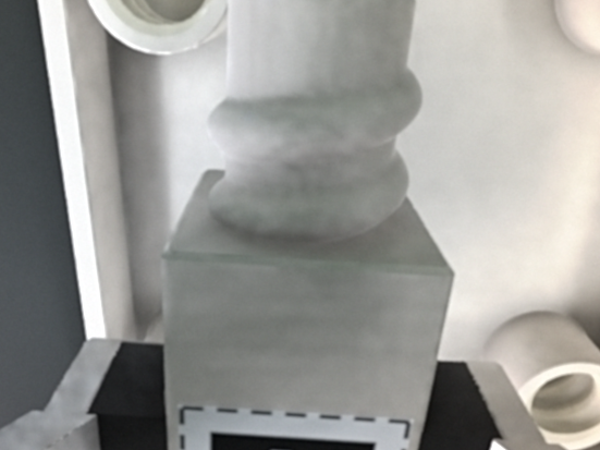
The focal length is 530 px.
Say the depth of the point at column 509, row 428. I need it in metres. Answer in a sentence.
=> From the viewpoint of this photo, the point at column 509, row 428 is 0.06 m away.
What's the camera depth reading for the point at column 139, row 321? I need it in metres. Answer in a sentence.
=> Along the camera's viewing axis, the point at column 139, row 321 is 0.17 m out.
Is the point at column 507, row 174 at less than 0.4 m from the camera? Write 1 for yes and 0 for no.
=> 1
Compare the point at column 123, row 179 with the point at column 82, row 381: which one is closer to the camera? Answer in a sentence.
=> Between the point at column 123, row 179 and the point at column 82, row 381, the one closer to the camera is the point at column 82, row 381.
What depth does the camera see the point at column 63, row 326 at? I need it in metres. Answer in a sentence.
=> From where the picture was taken, the point at column 63, row 326 is about 0.18 m away.
